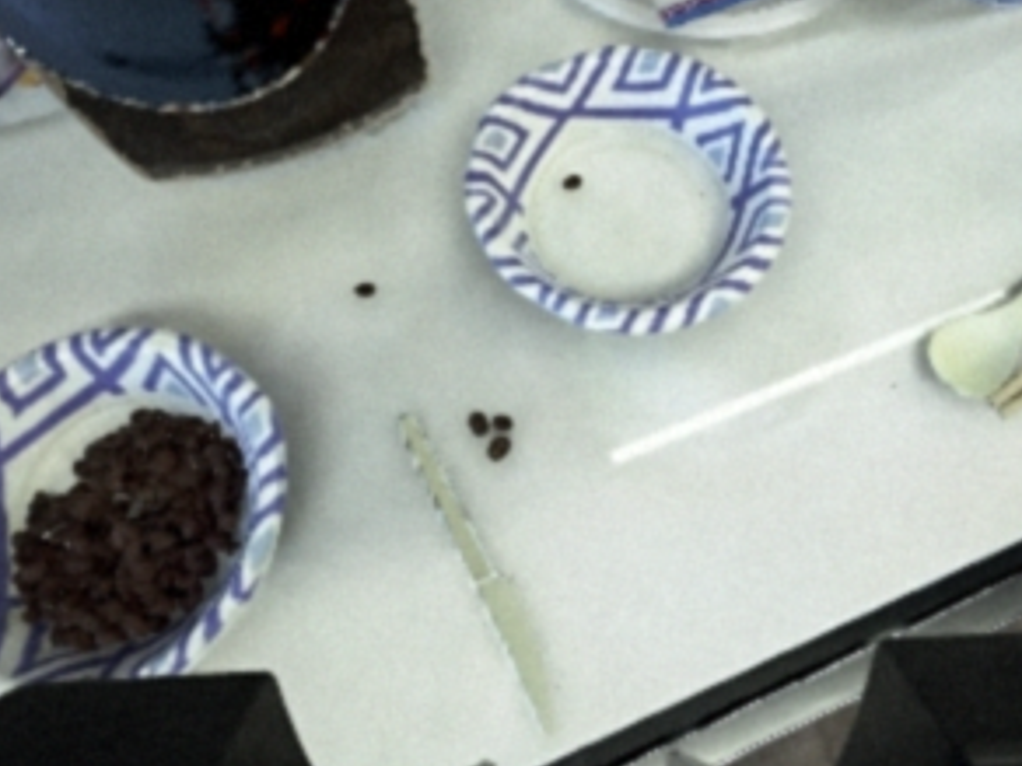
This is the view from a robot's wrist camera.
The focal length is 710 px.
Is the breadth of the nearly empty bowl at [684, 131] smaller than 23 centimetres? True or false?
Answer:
True
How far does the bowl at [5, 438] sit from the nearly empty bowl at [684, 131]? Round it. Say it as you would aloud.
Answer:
Thirty-four centimetres
